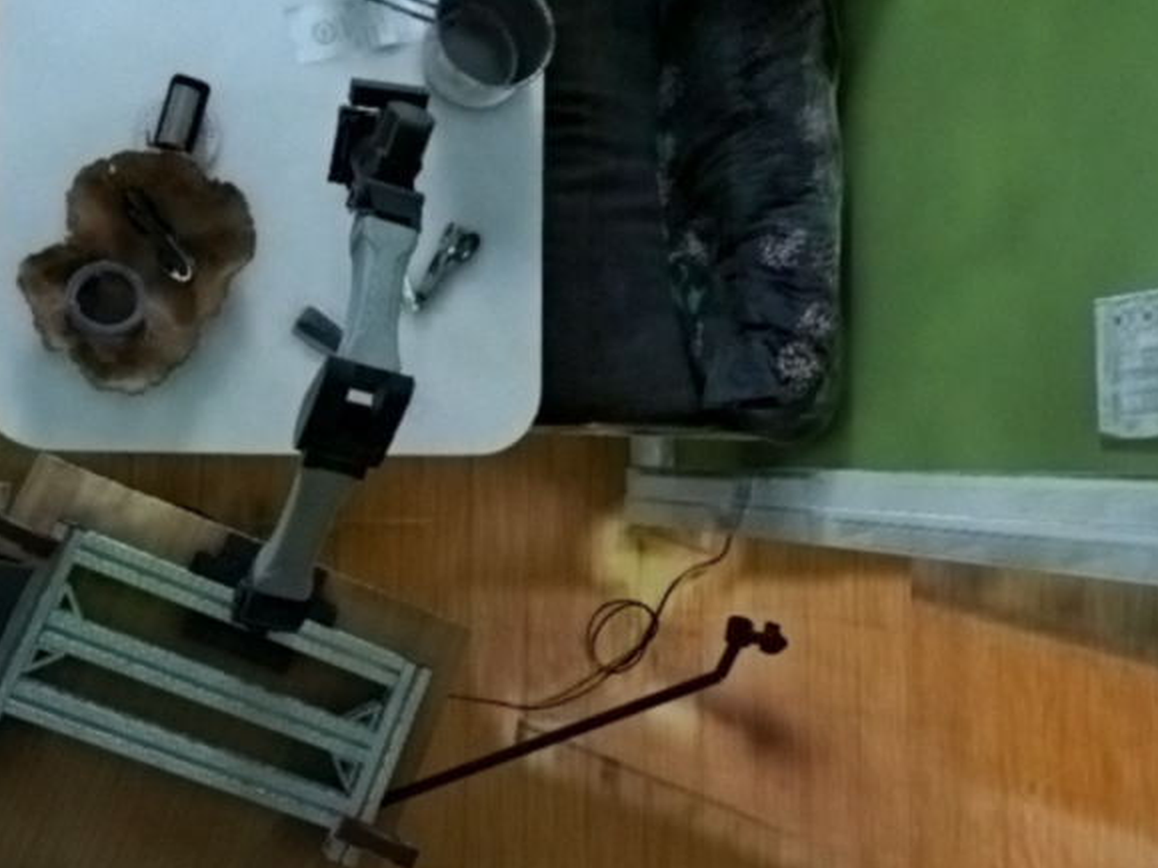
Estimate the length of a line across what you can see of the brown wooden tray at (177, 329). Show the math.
Physical size ≈ 29.4 cm
Edges: (73, 361), (199, 165)
Size in the image = sqrt((199 - 73)^2 + (361 - 165)^2) = 233 px
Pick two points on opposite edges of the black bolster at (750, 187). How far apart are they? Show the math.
Physical size ≈ 29.4 cm
Edges: (660, 187), (841, 187)
Size in the image = 841 - 660 = 181 px
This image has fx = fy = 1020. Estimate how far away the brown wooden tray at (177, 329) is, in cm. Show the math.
Depth = focal length * physical size / size in the image = 1020 * 29.4 / 233 = 128.7 cm
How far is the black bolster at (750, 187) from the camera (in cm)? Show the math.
Depth = focal length * physical size / size in the image = 1020 * 29.4 / 181 = 165.7 cm
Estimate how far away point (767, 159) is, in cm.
164.8
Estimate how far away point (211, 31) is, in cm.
137.7
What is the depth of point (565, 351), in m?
1.711
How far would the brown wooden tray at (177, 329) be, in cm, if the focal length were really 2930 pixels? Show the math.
Depth = focal length * physical size / size in the image = 2930 * 29.4 / 233 = 369.7 cm
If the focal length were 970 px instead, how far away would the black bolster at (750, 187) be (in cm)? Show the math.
Depth = focal length * physical size / size in the image = 970 * 29.4 / 181 = 157.6 cm
